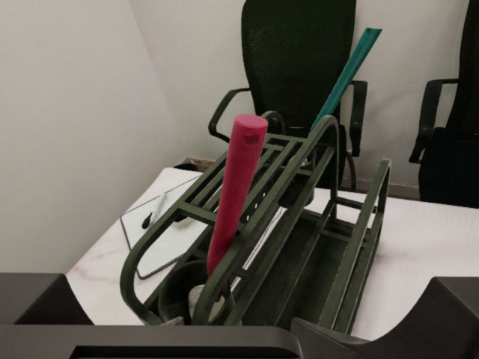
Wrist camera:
For a student exercise: find the displacement, in the gripper frame, from the fingertips to the utensil at pixel (245, 158). Report lengths in inches.
=> Right 0.2 inches, up 2.8 inches, forward 2.8 inches
Please state the horizontal and vertical adjustment that aligns the gripper's axis with the spot at pixel (362, 55). Report lengths in inches.
=> Right 6.5 inches, up 5.7 inches
lateral delta fingertips to the dark green kitchen rack at pixel (325, 253)
Report lengths in inches.
=> Right 6.2 inches
Gripper fingertips — closer to the spot at pixel (287, 278) or the spot at pixel (243, 302)?
=> The spot at pixel (243, 302)
Determine if the end effector, advanced 6 inches along its pointing direction, would still be short of the dark green kitchen rack at pixel (325, 253). Return a boolean.
=> True
how far till the fingertips are even with the spot at pixel (362, 55)
Report lengths in inches.
=> 11.1 inches
